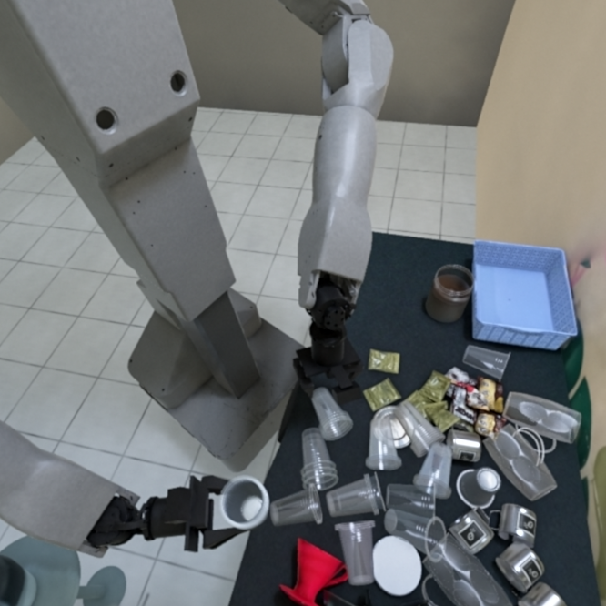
Estimate the distance between the camera and the blue plastic basket located at column 507, row 281.
Options: 38.8 inches | 22.8 inches
38.8 inches
Any idea how far the blue plastic basket located at column 507, row 281 is from the point at column 573, row 530?
Options: 41.2 inches | 12.5 inches | 22.7 inches
22.7 inches
Can you measure the clear cup located at column 382, row 446 to the point at column 582, row 537?
Options: 14.8 inches | 3.6 inches | 9.3 inches | 5.8 inches
14.8 inches
What distance separates the point at column 91, row 131 from the camera?
Options: 54.7 inches | 19.5 inches | 32.6 inches | 91.6 inches
19.5 inches
